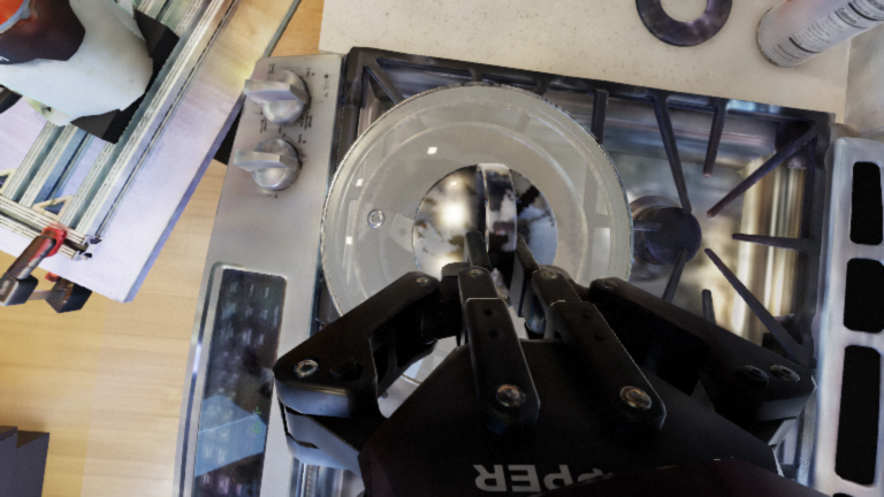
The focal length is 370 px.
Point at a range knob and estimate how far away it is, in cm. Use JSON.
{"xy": [281, 92], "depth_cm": 35.4}
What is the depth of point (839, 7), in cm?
35.8
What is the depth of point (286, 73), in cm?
36.9
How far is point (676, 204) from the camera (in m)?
0.455
